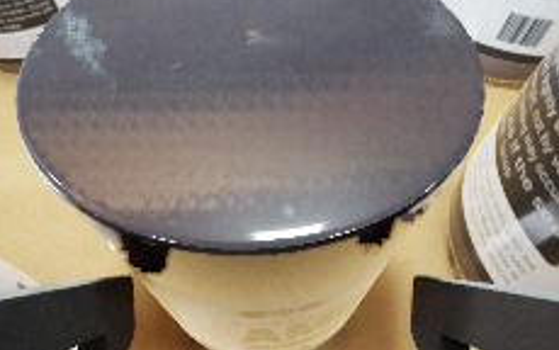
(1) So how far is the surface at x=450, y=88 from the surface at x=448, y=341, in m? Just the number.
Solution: 0.048
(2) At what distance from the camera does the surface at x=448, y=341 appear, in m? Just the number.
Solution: 0.074
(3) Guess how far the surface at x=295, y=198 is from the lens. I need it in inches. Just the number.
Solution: 2.1
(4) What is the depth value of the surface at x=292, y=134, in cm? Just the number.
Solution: 6.0
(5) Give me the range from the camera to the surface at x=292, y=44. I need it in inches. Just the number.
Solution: 2.9
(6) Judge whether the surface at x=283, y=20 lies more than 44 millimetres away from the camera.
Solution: Yep
